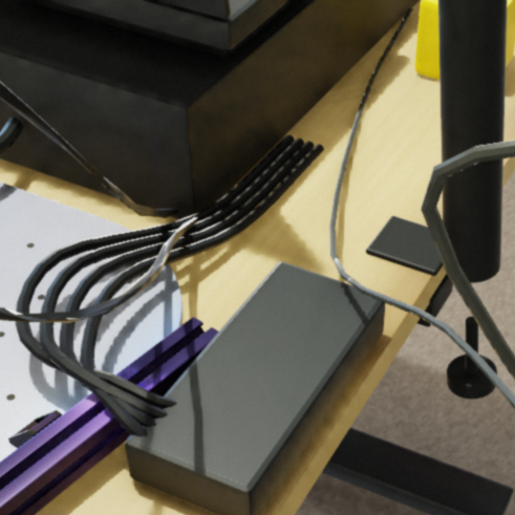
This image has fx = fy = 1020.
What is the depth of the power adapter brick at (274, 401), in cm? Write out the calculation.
Actual span ≈ 8.3 cm
Edges: (201, 352), (316, 429)
Span in the image = √((316 − 201)² + (429 − 352)²) = 138 px
Distance = focal length × actual span / span in the image = 1020 × 8.3 / 138 = 61.3 cm
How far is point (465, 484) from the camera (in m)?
1.45
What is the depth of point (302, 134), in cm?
85.4
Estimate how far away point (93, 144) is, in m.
0.74
